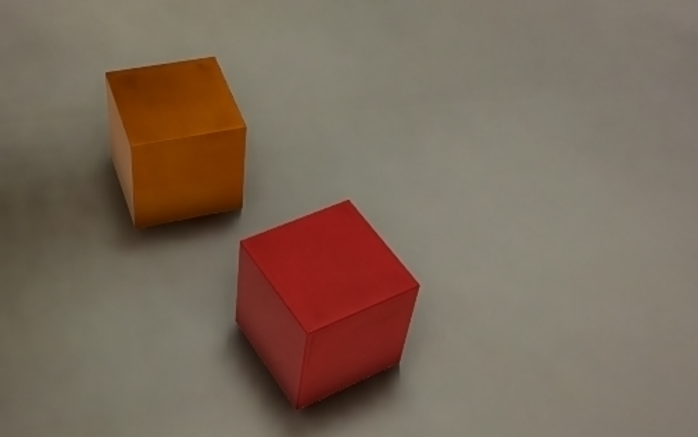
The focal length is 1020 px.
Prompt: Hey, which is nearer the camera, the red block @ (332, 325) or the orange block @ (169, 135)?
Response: the red block

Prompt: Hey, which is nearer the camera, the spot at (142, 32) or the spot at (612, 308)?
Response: the spot at (612, 308)

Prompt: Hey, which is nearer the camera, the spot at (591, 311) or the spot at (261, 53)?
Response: the spot at (591, 311)

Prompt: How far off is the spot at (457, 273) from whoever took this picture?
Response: 364mm

